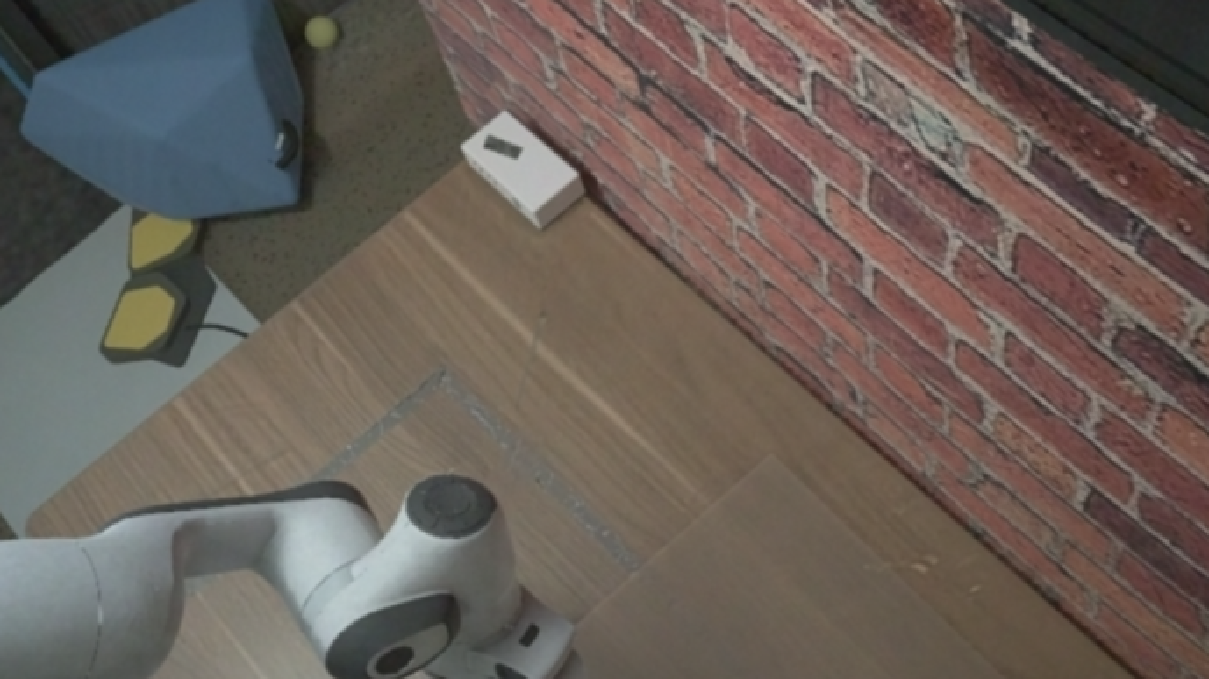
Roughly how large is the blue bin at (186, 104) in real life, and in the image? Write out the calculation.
Real size ≈ 45.8 cm
Opposite edges: (60, 162), (298, 82)
Apparent size = √((298 - 60)² + (162 - 82)²) = 251 px
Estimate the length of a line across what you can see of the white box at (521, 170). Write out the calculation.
Real size ≈ 8.2 cm
Opposite edges: (500, 194), (547, 143)
Apparent size = √((547 - 500)² + (194 - 143)²) = 69 px
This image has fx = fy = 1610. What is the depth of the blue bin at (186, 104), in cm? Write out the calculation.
Depth = focal length × real size / apparent size = 1610 × 45.8 / 251 = 293.8 cm
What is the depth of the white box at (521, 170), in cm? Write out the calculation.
Depth = focal length × real size / apparent size = 1610 × 8.2 / 69 = 191.3 cm
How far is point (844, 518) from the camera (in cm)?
162.1
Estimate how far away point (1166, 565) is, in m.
1.30
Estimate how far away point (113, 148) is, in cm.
283.6
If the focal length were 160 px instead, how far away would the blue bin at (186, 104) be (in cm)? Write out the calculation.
Depth = focal length × real size / apparent size = 160 × 45.8 / 251 = 29.2 cm
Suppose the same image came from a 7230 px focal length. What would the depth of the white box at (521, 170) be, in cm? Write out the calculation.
Depth = focal length × real size / apparent size = 7230 × 8.2 / 69 = 859.2 cm
